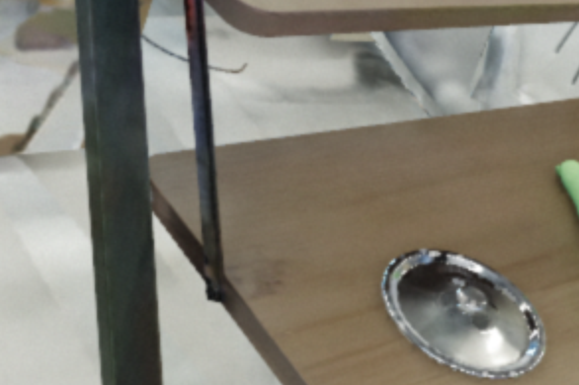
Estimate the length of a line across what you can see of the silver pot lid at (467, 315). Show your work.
True size ~ 9.7 cm
Opposite edges: (384, 274), (543, 353)
Size in the image = sqrt((543 - 384)**2 + (353 - 274)**2) = 178 px
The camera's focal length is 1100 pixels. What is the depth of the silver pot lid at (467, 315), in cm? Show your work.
Distance = focal length * true size / size in the image = 1100 * 9.7 / 178 = 59.9 cm
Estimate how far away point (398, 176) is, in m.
0.698
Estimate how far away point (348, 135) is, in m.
0.715
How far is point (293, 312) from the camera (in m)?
0.557
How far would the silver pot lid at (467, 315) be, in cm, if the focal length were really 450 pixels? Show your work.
Distance = focal length * true size / size in the image = 450 * 9.7 / 178 = 24.5 cm
